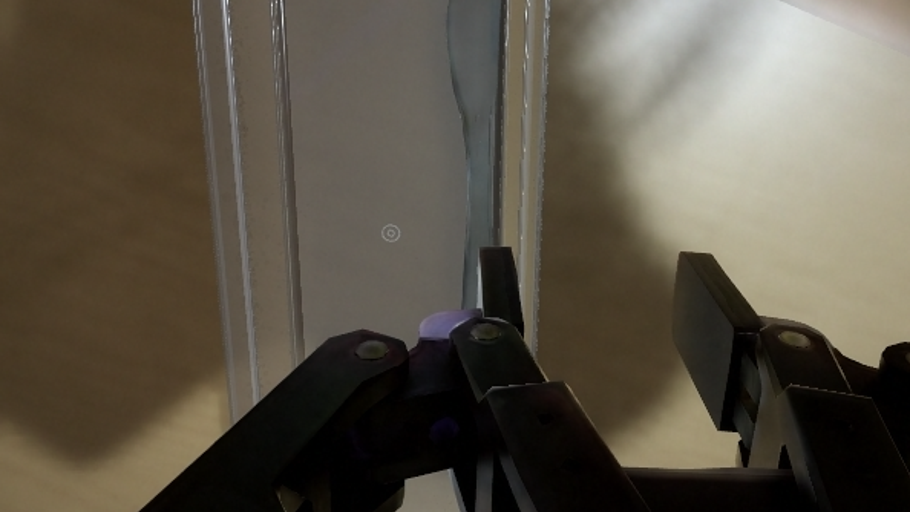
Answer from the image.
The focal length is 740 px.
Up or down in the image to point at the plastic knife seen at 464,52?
Up.

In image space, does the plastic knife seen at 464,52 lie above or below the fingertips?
Above.

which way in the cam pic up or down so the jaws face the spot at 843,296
Down.

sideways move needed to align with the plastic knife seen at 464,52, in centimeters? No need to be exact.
Left 3 cm.

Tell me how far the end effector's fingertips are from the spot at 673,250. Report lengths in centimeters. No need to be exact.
9 cm.

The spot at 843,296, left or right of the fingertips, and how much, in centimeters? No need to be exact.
Right 10 cm.

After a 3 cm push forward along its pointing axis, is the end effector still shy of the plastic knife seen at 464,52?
Yep.

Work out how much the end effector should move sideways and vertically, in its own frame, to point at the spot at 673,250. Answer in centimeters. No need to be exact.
Right 4 cm, then down 2 cm.

